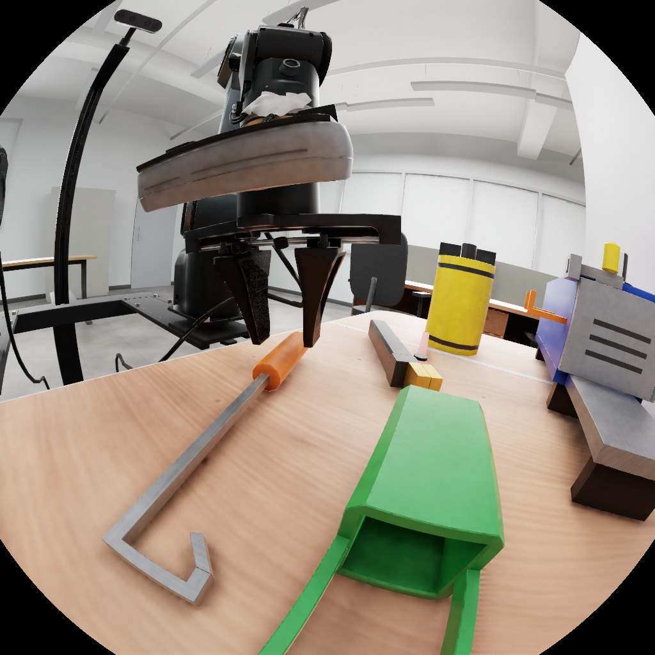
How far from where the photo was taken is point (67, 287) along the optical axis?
1.060 ft

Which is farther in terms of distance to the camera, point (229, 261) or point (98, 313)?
point (98, 313)

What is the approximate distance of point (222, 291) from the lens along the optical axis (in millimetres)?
283

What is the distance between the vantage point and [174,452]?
9.9cm

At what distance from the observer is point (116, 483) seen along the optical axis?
0.071m

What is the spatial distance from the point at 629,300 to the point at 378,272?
1804 millimetres

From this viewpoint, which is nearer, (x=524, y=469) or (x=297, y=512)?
(x=297, y=512)

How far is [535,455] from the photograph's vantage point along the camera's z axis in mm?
118

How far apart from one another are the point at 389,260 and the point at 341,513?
1829 mm

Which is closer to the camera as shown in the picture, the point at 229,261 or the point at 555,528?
the point at 555,528

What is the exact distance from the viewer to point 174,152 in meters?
0.093

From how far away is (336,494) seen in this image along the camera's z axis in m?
0.095

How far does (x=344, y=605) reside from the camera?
0.156 ft

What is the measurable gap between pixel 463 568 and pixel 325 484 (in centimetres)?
6.7

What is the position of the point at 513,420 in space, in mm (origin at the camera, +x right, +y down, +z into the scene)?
(139, 70, 159)

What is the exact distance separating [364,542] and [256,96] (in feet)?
0.770

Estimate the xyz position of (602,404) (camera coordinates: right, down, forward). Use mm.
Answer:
(170, 47, 98)
